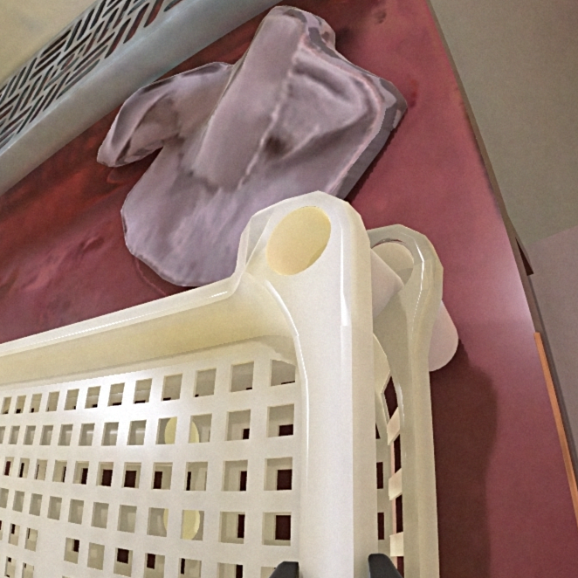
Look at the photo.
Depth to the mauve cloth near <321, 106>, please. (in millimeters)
232mm.
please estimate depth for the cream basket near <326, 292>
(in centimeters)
10.7cm.
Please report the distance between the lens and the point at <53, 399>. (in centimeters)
26.2cm.
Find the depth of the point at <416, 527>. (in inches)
4.1in.
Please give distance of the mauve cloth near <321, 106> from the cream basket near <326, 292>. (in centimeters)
14.9cm.
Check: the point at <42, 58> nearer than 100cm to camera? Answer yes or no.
Yes.
